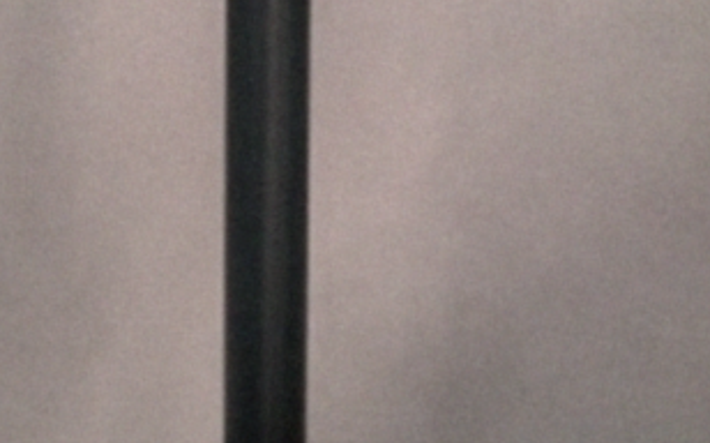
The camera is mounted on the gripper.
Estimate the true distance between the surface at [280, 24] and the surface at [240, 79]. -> 0.5 cm
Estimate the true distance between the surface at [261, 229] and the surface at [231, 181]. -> 0.4 cm
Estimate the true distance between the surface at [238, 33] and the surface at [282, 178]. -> 1.1 cm
